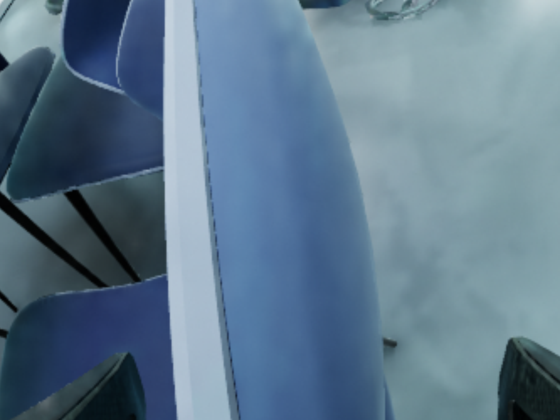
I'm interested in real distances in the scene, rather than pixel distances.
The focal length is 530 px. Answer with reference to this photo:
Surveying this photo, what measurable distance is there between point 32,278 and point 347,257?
56.17 inches

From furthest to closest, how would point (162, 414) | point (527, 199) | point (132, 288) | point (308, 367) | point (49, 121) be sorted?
point (527, 199) > point (49, 121) > point (132, 288) > point (162, 414) > point (308, 367)

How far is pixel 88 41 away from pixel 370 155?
71.7 centimetres

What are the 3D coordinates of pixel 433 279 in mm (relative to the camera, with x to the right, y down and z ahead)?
(265, 124, 893)

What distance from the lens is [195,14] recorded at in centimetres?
8.3

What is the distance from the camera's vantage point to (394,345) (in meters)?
0.848

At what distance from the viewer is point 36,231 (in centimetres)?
95.5

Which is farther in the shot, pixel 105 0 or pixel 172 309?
pixel 105 0

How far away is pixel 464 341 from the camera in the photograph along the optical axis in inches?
32.00

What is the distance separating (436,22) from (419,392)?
88.2 cm

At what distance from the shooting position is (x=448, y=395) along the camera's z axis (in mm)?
779

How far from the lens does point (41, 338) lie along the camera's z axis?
55.4 cm

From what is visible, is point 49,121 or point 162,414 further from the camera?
point 49,121

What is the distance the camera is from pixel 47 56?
98.0 centimetres

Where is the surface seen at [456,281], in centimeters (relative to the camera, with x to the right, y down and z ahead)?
(30.2, 12.6, 87.3)

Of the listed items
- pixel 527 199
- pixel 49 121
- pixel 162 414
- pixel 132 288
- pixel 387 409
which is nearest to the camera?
pixel 387 409

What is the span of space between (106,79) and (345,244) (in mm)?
478

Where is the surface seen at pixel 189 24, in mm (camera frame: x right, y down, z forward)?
(-15, -29, 80)

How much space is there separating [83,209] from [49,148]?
0.145 meters

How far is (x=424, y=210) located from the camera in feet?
3.180

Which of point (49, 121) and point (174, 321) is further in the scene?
point (49, 121)

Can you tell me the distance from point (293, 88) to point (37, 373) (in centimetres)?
55.7

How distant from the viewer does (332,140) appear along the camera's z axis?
3.62 inches
